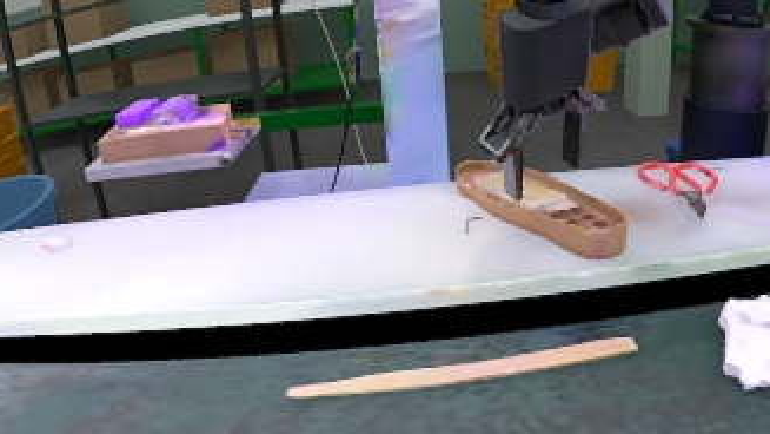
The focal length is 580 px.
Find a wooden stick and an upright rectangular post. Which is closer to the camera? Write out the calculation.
Wooden stick: pixel (495, 366), depth ≈ 48.6 cm
Upright rectangular post: pixel (410, 142), depth ≈ 84.9 cm
Comparison: 48.6 < 84.9
Closer: wooden stick
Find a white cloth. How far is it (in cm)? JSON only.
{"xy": [749, 352], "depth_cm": 44.2}
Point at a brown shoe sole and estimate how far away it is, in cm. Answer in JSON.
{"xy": [585, 213], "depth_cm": 60.2}
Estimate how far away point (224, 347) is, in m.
0.544
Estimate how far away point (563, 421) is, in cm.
43.0
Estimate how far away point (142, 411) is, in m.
0.456
